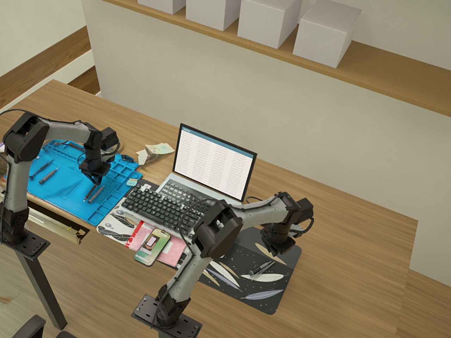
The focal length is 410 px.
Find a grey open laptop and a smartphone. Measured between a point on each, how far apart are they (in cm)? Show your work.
Grey open laptop: pixel (200, 150), depth ≈ 156.2 cm
Smartphone: pixel (150, 248), depth ≈ 141.4 cm
Difference in the image plane ≈ 38.2 cm
Depth difference = 156.2 - 141.4 = 14.8 cm
Straight-line distance = √(difference in the image plane² + depth difference²) = √(38.2² + 14.8²) = 41.0 cm
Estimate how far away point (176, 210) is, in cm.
150.4
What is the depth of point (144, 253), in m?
1.40
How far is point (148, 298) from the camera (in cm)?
128.6
